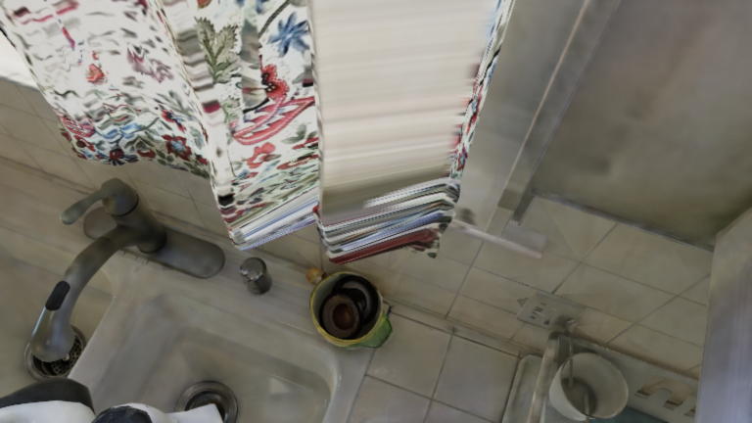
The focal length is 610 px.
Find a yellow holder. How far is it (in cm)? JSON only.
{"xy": [370, 334], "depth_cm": 92.1}
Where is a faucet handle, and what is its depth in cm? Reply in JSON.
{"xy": [112, 191], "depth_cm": 86.3}
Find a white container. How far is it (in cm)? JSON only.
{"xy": [588, 365], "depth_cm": 89.3}
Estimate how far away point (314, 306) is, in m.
0.968
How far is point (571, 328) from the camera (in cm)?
82.6
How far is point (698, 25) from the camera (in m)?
0.391
